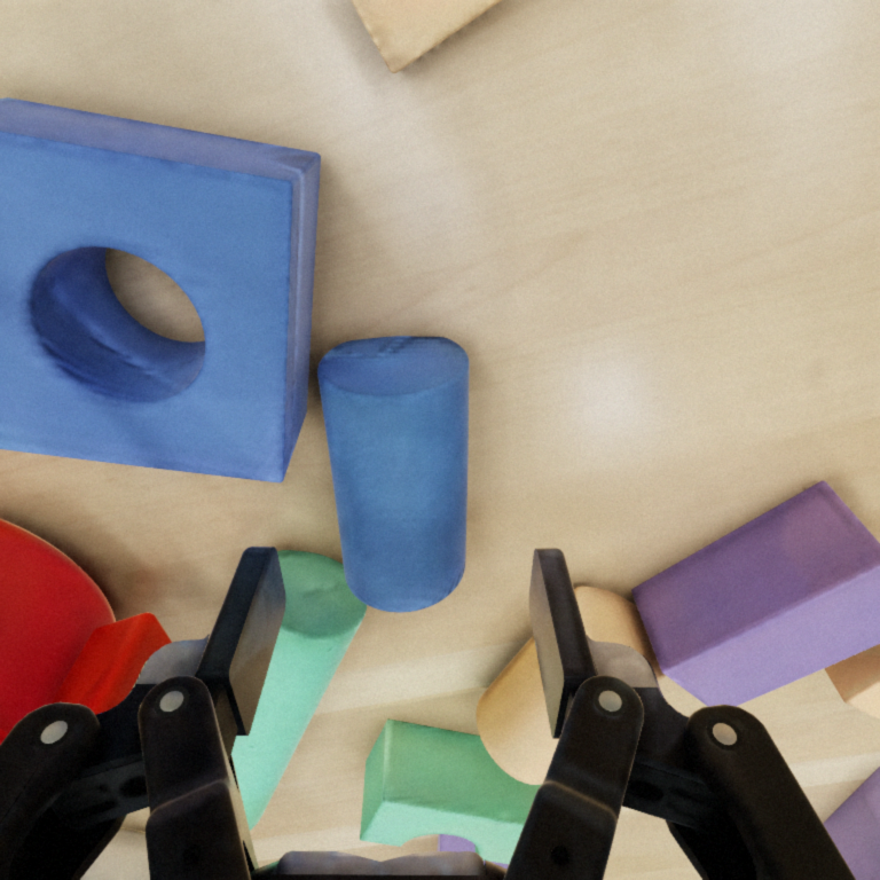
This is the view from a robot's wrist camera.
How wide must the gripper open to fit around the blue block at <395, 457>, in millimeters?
38 mm
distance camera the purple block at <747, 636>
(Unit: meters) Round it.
0.19 m
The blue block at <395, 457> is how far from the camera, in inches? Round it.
6 in
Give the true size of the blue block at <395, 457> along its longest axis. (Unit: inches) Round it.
3 in
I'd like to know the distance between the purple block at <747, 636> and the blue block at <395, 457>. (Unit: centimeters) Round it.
13 cm
